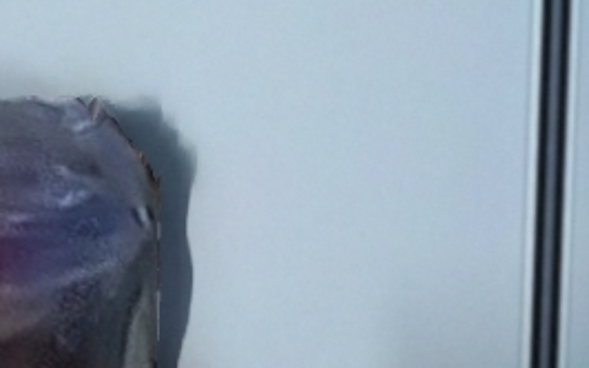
Operator: Range to the surface at (481,331) in inches? Answer in JSON.
Robot: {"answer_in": 12.9}
Operator: How far does the camera sit from the surface at (501,160) in inches? Answer in JSON.
Robot: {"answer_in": 12.6}
Operator: Find the depth of the surface at (326,5). Report lengths in inches. Answer in JSON.
Robot: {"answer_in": 13.3}
Operator: At what distance from the camera does the surface at (501,229) appear in inches? Answer in JSON.
Robot: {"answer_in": 12.7}
Operator: What's the z-distance of the surface at (189,262) from the camera in inches? Answer in JSON.
Robot: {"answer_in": 14.3}
Operator: What's the range from the camera to the surface at (229,69) in inches? Answer in JSON.
Robot: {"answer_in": 13.8}
Operator: What's the depth of the surface at (335,269) in this frame in inches? Answer in JSON.
Robot: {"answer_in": 13.5}
Operator: What is the true 3D distance from the surface at (189,262) to the surface at (326,5) in inches? Answer in JSON.
Robot: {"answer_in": 2.9}
